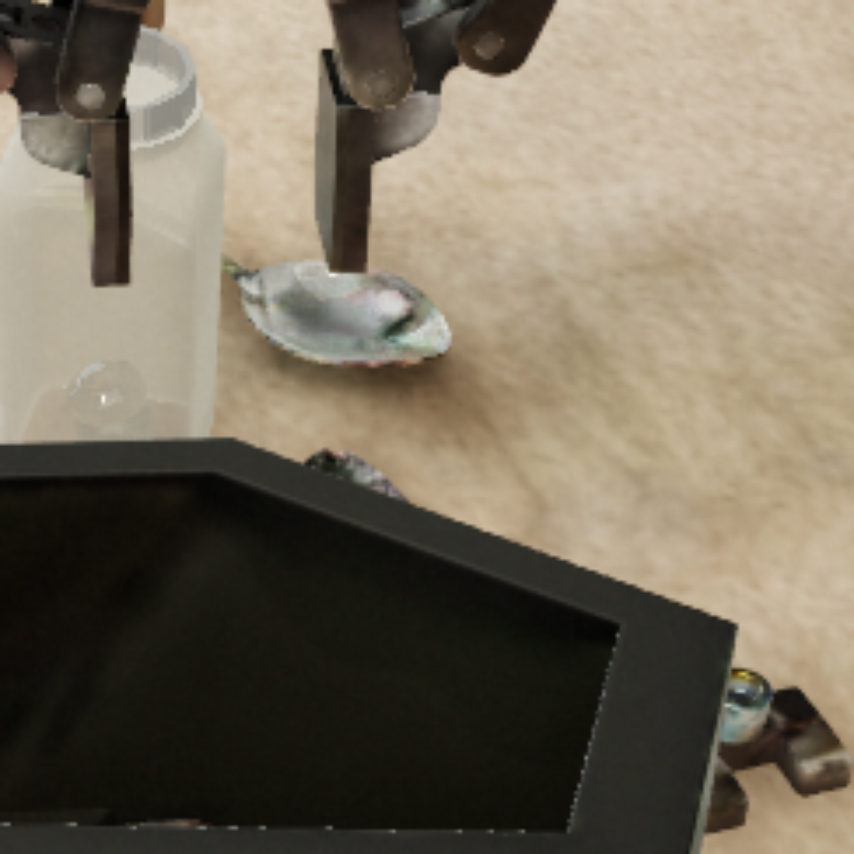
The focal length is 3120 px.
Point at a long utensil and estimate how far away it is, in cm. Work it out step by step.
Location: (383, 302)
Edge pixels: (241, 300), (447, 328)
Apparent size = sqrt((447 - 241)^2 + (328 - 300)^2) = 208 px
True size ≈ 4.9 cm
Depth = focal length * true size / apparent size = 3120 * 4.9 / 208 = 73.5 cm
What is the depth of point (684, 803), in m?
0.202
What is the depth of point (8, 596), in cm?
23.5
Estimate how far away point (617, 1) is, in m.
0.862
